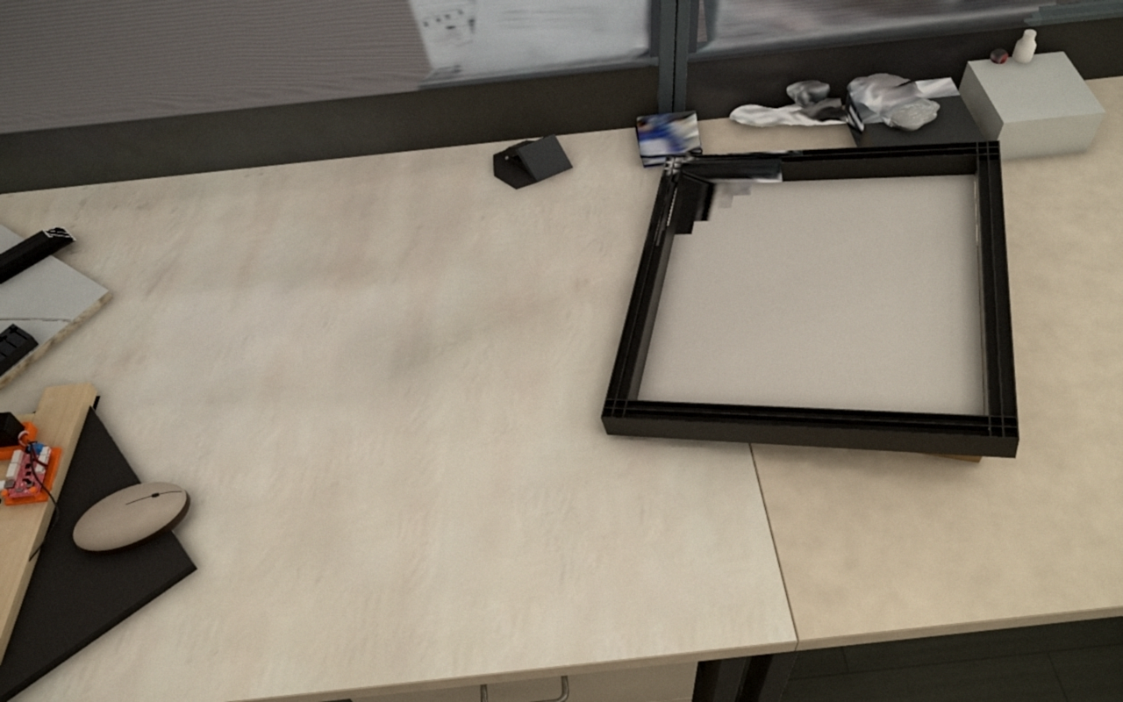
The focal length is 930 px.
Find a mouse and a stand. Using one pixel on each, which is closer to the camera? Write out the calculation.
Mouse: at (162, 512), depth: about 94.5 cm
Stand: at (512, 162), depth: about 126.9 cm
Comparison: 94.5 < 126.9
Closer to the camera: mouse
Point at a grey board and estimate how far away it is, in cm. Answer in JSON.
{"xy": [51, 312], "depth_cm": 115.0}
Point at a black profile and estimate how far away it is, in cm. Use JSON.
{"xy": [10, 260], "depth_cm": 117.7}
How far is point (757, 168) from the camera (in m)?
1.178
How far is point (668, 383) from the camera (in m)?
1.027
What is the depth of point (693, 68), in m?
1.248
